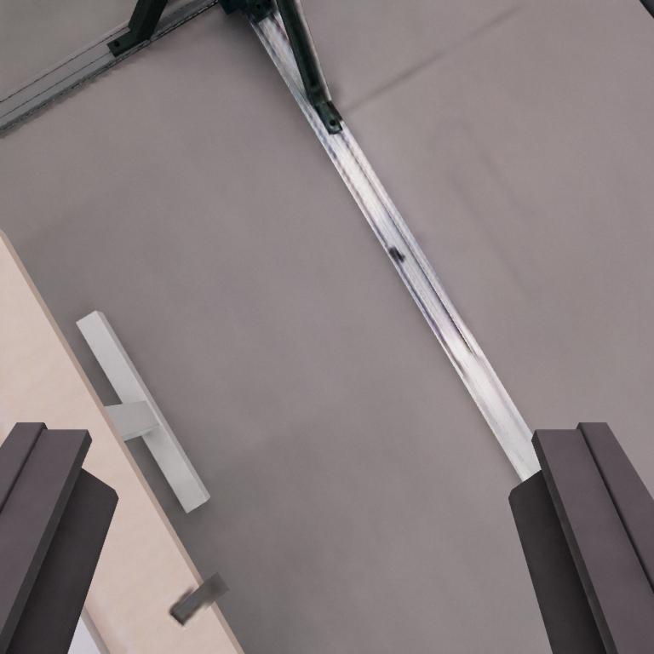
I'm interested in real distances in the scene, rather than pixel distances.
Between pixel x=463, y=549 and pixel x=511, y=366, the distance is 402 millimetres.
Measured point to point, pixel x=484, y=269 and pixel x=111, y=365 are 830 millimetres apart.
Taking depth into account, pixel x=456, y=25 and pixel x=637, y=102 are 446 millimetres apart.
